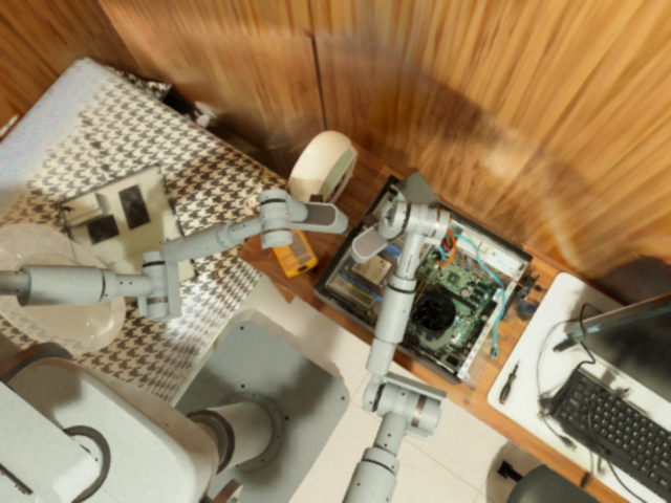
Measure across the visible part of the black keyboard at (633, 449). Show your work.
True size ≈ 14.1 cm
Edge pixels: (620, 469), (654, 421)
Size in the image = √((654 − 620)² + (469 − 421)²) = 59 px
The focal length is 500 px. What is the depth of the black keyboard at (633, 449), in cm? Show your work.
Distance from the camera = focal length × true size / size in the image = 500 × 14.1 / 59 = 119.5 cm
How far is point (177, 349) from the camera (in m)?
1.515
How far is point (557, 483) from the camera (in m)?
1.487
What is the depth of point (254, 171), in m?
1.582
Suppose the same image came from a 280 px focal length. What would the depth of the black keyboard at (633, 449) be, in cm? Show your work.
Distance from the camera = focal length × true size / size in the image = 280 × 14.1 / 59 = 66.9 cm
